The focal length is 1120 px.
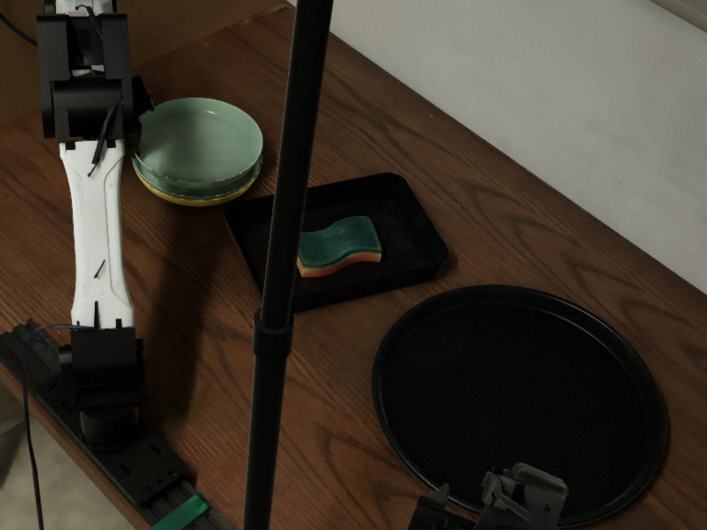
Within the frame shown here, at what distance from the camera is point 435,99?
69.69 inches

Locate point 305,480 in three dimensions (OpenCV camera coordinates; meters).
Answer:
(-0.055, 0.246, 1.271)

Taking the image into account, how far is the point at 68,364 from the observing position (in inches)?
45.86

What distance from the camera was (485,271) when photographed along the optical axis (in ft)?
5.030

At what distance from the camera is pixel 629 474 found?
1322mm

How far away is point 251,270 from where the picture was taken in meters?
1.480

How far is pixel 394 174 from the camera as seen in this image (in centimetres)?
158.6

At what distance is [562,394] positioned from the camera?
1395 millimetres

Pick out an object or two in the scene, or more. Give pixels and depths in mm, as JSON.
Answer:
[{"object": "cream yellow plate", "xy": [217, 201], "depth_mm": 1545}, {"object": "pale green plate", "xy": [203, 151], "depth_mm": 1581}, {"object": "sponge", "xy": [354, 244], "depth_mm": 1497}]

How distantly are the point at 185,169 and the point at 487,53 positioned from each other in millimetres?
475

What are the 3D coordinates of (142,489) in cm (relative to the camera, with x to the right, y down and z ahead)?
(-22.8, 24.1, 120.2)

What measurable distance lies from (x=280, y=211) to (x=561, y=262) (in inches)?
34.98

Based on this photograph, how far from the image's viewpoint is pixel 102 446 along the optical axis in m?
1.222

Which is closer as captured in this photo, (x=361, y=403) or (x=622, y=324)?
(x=361, y=403)

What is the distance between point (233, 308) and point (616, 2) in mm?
631

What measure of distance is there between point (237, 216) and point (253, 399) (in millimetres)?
667

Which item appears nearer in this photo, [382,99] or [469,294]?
[469,294]
